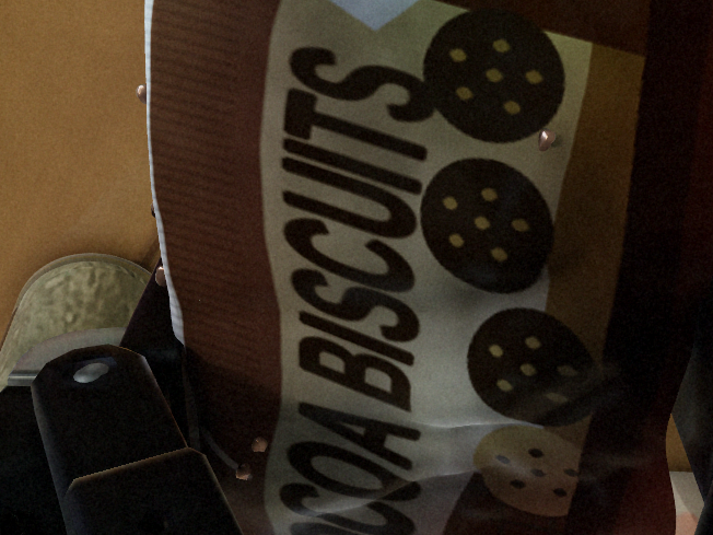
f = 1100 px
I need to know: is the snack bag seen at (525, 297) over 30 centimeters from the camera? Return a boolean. false
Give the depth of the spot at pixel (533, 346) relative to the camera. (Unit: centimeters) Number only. 12.1
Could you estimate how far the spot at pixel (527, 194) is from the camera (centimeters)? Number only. 11.6
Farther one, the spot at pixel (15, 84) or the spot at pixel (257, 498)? spot at pixel (15, 84)
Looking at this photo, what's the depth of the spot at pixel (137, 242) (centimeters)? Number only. 30.6
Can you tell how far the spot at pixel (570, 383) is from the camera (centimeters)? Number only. 12.6
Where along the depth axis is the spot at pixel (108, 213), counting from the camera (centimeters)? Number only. 30.2
